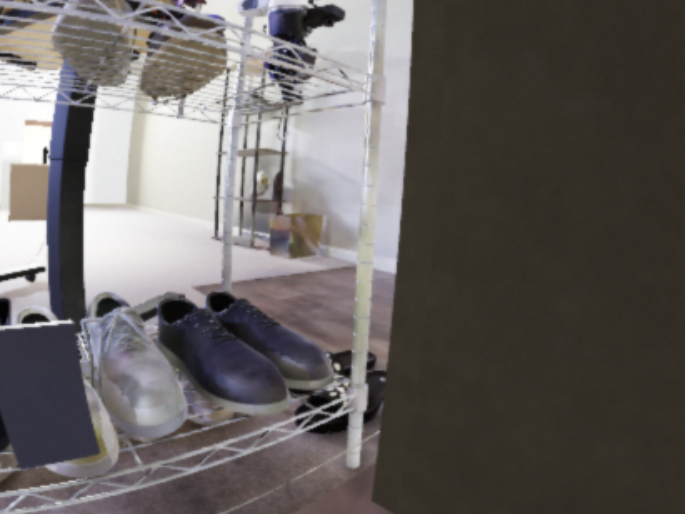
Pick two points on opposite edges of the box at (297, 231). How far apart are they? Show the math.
Physical span ≈ 34.6 cm
Edges: (270, 228), (320, 235)
Apparent span = sqrt((320 - 270)^2 + (235 - 228)^2) = 50 px
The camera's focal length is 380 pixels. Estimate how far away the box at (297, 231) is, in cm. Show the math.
Distance = focal length * physical span / apparent span = 380 * 34.6 / 50 = 263.0 cm
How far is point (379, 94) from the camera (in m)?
0.48
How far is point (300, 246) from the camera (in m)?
2.45
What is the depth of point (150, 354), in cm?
40.7
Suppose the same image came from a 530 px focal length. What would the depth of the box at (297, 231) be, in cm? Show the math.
Distance = focal length * physical span / apparent span = 530 * 34.6 / 50 = 366.8 cm
